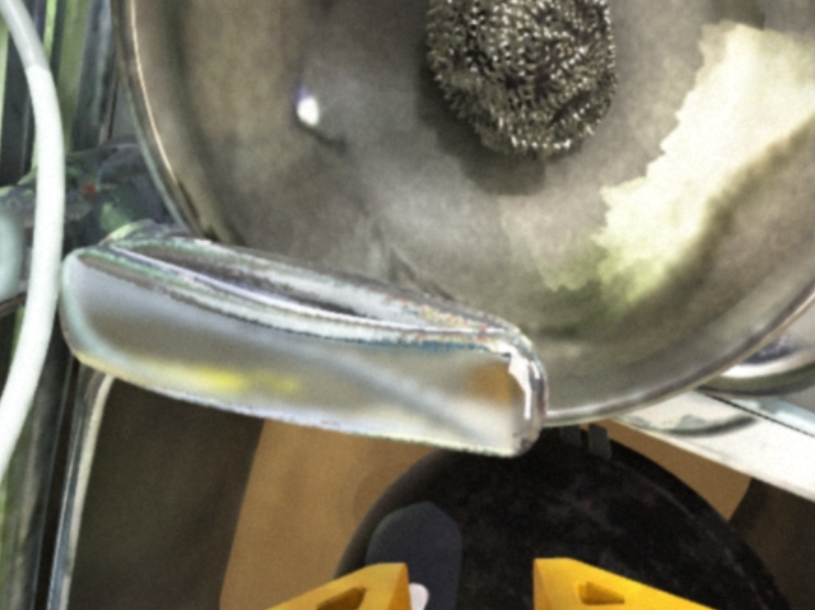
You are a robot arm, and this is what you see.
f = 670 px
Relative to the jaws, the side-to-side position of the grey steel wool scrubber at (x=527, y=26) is 17 millimeters right.
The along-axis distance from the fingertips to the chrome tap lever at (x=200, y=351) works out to 63 millimeters.
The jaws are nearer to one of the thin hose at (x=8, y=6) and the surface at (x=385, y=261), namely the surface at (x=385, y=261).
